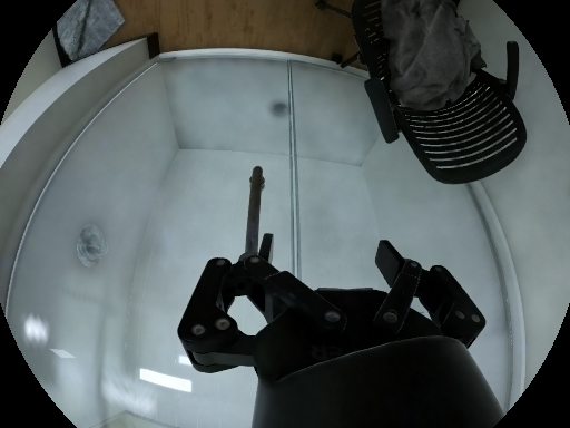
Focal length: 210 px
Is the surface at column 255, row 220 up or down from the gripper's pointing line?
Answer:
Down.
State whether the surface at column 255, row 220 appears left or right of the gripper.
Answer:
Left.
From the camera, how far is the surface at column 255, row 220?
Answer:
Roughly 30.5 centimeters.
